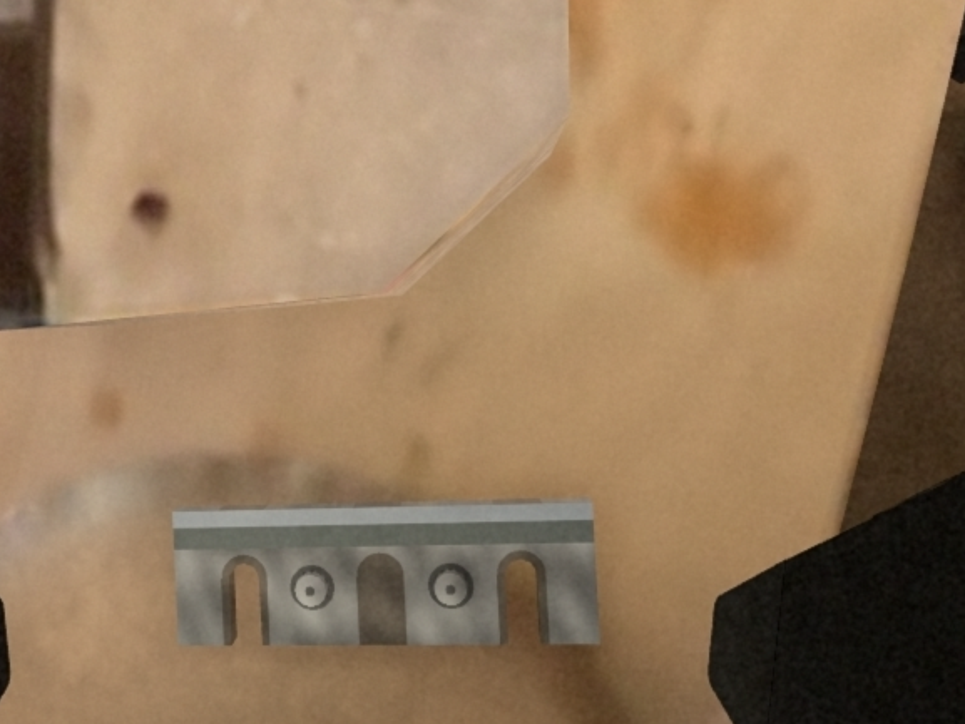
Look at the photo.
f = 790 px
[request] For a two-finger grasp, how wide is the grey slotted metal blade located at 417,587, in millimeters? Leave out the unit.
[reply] 28
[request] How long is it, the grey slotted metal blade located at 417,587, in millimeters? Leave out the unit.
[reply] 85
